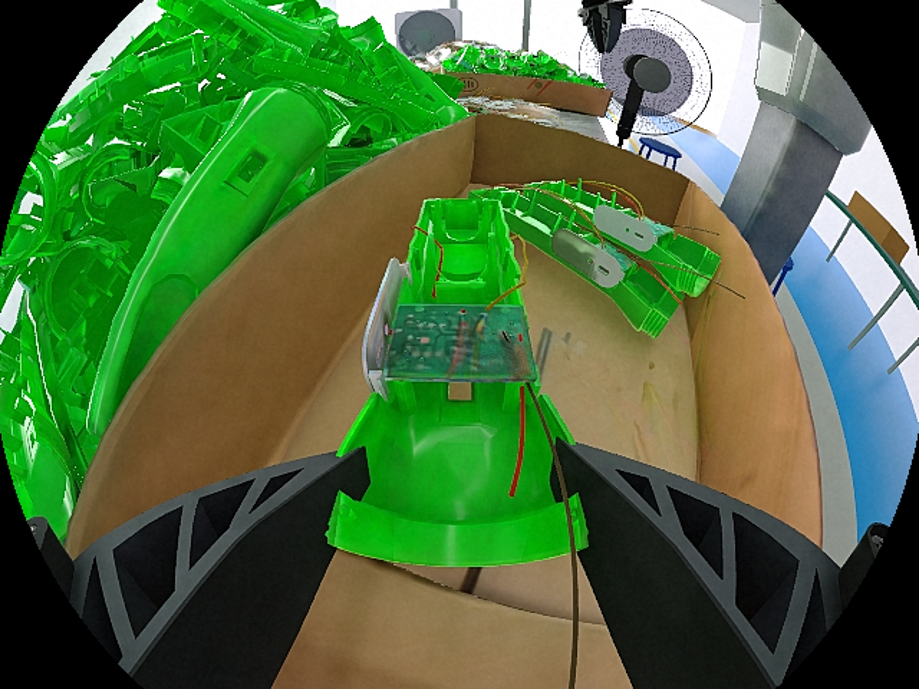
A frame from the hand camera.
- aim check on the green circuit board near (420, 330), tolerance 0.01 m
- no
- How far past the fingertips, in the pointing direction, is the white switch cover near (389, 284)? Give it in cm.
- approximately 3.2 cm
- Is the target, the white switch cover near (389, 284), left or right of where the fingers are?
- left
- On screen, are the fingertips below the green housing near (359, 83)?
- yes
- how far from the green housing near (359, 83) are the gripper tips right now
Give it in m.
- approximately 0.268 m
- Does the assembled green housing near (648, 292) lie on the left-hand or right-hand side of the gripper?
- right
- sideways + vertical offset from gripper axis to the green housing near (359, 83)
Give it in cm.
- left by 7.7 cm, then up by 19.8 cm
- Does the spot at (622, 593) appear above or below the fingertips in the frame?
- below
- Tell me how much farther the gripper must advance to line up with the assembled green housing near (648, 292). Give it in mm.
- approximately 131 mm
